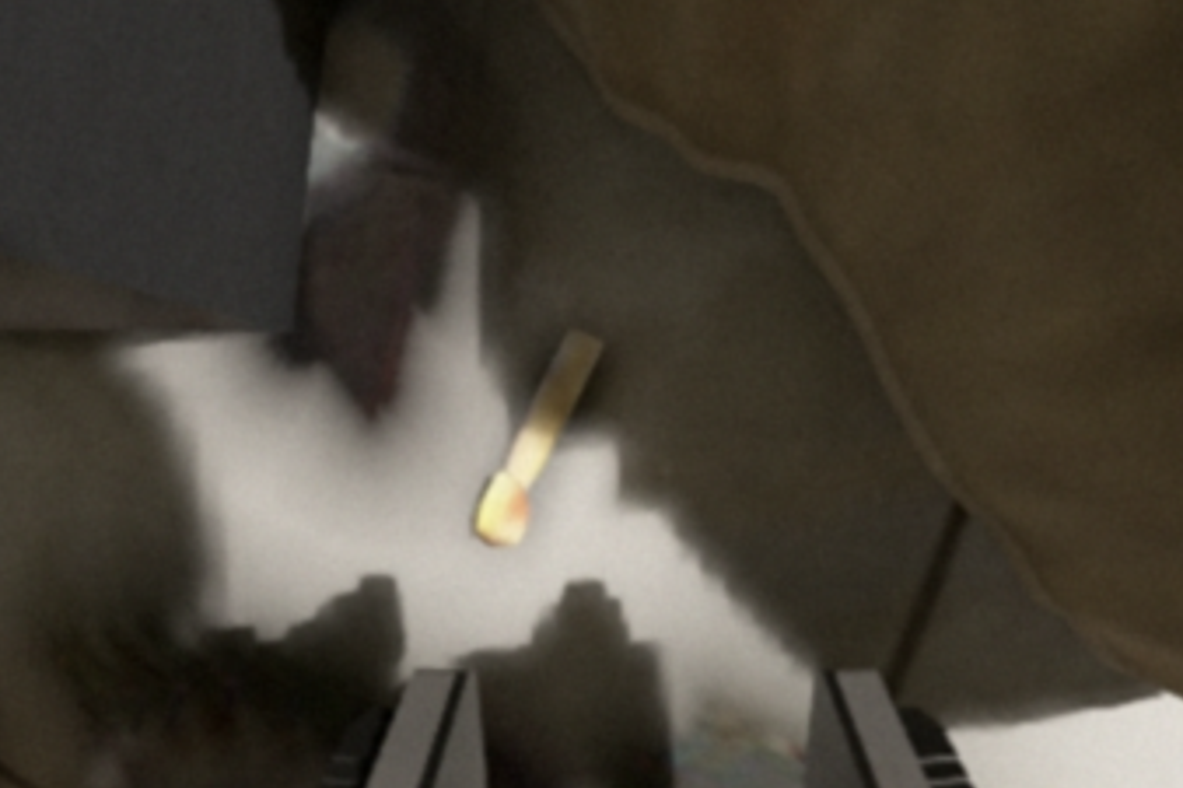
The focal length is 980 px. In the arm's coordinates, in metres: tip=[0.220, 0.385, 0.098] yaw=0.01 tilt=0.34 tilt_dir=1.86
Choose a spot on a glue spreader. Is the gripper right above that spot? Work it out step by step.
Glue spreader: pixel (523, 464)
Where the gripper would land: (687, 604)
Error right in the image ~ -0.038 m
Error up in the image ~ 0.034 m
Image right, in the arm's axes = (cos(yaw), sin(yaw)) = (cos(0.01), sin(0.01)) = (1.000, 0.010)
Image up, in the arm's axes = (-sin(yaw), cos(yaw)) = (-0.010, 1.000)
Move = error right * image right + error up * image up = -0.038 * (1.000, 0.010) + 0.034 * (-0.010, 1.000) = (-0.038, 0.034) m
Goal = tip + move = (0.220, 0.385) + (-0.038, 0.034) = (0.182, 0.419) m
Distance to move = sqrt((-0.038)**2 + 0.034**2) = 0.051 m
Lined up (within 0.02 m)? 0.051 >= 0.02, so no
